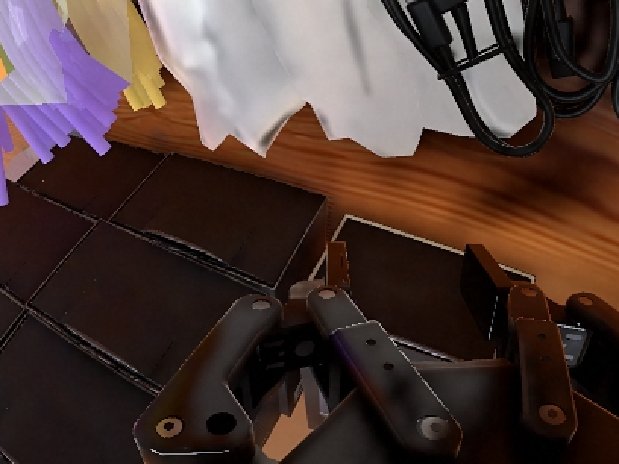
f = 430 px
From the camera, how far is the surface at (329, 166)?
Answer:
It's about 8.0 in away.
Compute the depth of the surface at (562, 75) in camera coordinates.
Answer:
Its depth is about 4.5 in.
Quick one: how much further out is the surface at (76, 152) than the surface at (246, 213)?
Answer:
My estimate is 2.0 in.
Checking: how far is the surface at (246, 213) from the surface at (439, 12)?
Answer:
They're about 5.2 in apart.
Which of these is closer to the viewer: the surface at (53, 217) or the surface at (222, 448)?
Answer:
The surface at (222, 448) is nearer.
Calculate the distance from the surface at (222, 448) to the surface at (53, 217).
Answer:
I'd say 7.9 in.
